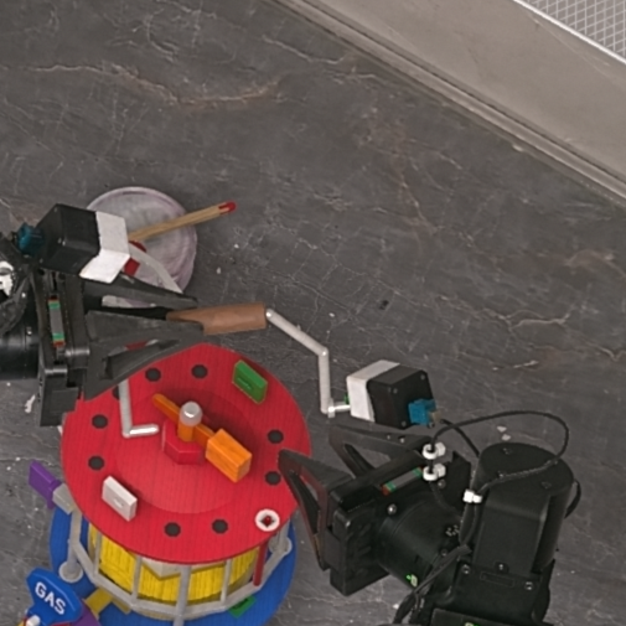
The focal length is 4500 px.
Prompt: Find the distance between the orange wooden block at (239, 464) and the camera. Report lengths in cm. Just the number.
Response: 289

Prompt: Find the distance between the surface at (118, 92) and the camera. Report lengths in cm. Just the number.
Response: 331

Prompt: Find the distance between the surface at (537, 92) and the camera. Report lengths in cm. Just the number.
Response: 332

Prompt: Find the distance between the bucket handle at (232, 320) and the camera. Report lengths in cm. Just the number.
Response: 273

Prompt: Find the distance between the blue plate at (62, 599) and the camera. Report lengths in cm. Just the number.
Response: 292

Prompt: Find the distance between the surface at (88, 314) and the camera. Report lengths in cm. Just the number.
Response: 269

